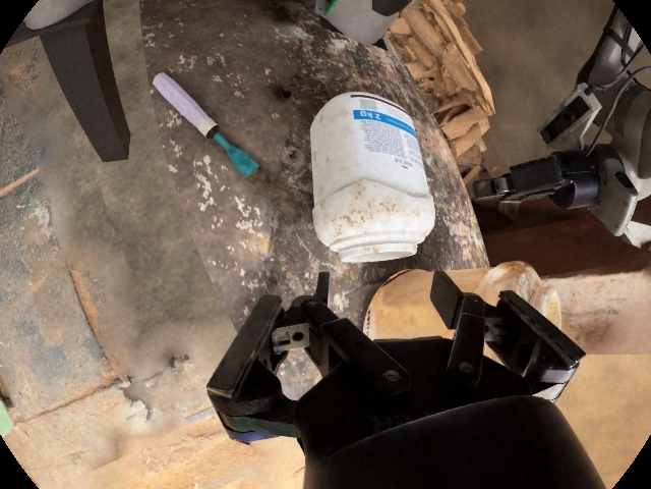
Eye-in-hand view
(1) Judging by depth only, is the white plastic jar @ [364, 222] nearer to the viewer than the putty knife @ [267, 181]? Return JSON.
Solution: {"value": true}
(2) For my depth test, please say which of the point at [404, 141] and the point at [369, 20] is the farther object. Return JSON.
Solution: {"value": "point at [369, 20]"}
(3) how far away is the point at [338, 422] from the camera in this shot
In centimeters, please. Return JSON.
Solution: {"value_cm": 6.0}
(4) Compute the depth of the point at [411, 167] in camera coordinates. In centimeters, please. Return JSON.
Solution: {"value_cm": 24.6}
